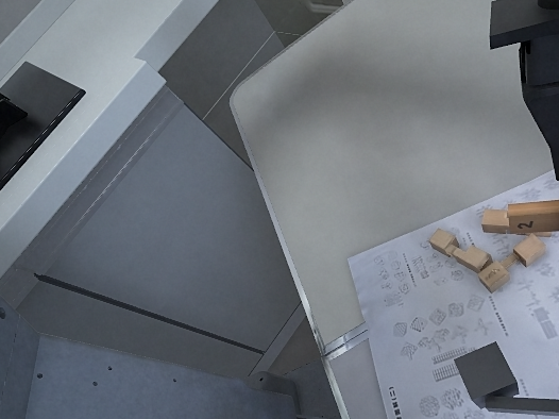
Judging by eye, the notched square bar at (468,258) is 14.0 inches from the camera.
The extra depth of pixel (486,255) over pixel (543,350) is 2.4 inches.
Relative to the camera, the slotted wooden bar at (520,216) sits at a depth of 7.9 inches.
The estimated depth of pixel (320,378) from the camera is 36.1 inches.
Comparing how far pixel (549,5) and pixel (464,397) are from the camera, the farther is pixel (464,397).
The range from the camera to pixel (506,44) is 6.7 inches.
Along the camera's viewing axis, pixel (44,126) is 33.7 inches out.
The real-world distance between the slotted wooden bar at (520,216) and the notched square bar at (468,258) is approximately 6.7 inches.
